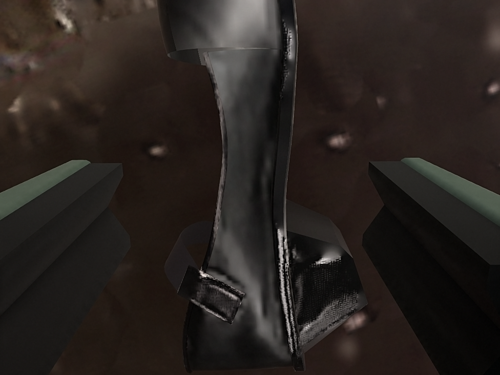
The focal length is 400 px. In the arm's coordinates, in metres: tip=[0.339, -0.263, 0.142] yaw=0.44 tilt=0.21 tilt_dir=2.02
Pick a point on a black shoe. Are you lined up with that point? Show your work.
Black shoe: pixel (301, 267)
Spot straight below the gripper: (247, 182)
Offset right in the image ≈ 0.020 m
Offset up in the image ≈ -0.034 m
Image right, in the arm's axes = (cos(yaw), sin(yaw)) = (cos(0.44), sin(0.44)) = (0.905, 0.426)
Image up, in the arm's axes = (-sin(yaw), cos(yaw)) = (-0.426, 0.905)
Move = offset right * image right + offset up * image up = 0.020 * (0.905, 0.426) + (-0.034) * (-0.426, 0.905) = (0.033, -0.022) m
Goal = tip + move = (0.339, -0.263) + (0.033, -0.022) = (0.372, -0.285) m
Distance to move = sqrt(0.033^2 + (-0.022)^2) = 0.040 m
Lined up (within 0.02 m)? 0.040 >= 0.02, so no
